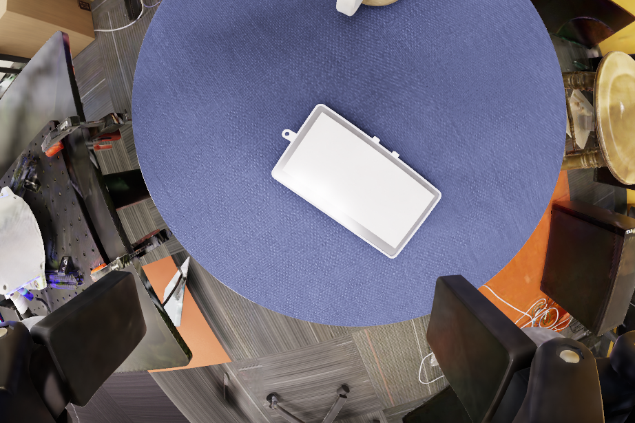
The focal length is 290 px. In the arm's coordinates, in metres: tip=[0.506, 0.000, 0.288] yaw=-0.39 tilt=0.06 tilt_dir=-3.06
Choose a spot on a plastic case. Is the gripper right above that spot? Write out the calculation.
Plastic case: at (321, 164)
Spot straight below the gripper: (313, 187)
Gap right in the image ≈ 0.008 m
Gap up in the image ≈ 0.025 m
Image right, in the arm's axes = (cos(yaw), sin(yaw)) = (cos(-0.39), sin(-0.39)) = (0.925, -0.380)
Image up, in the arm's axes = (-sin(yaw), cos(yaw)) = (0.380, 0.925)
Move = gap right × image right + gap up × image up = 0.008 × (0.925, -0.380) + 0.025 × (0.380, 0.925) = (0.017, 0.020) m
Goal = tip + move = (0.506, 0.000) + (0.017, 0.020) = (0.523, 0.020) m
Distance to move = √(0.017² + 0.020²) = 0.026 m
Lined up (within 0.02 m)? 0.026 ≥ 0.02, so no
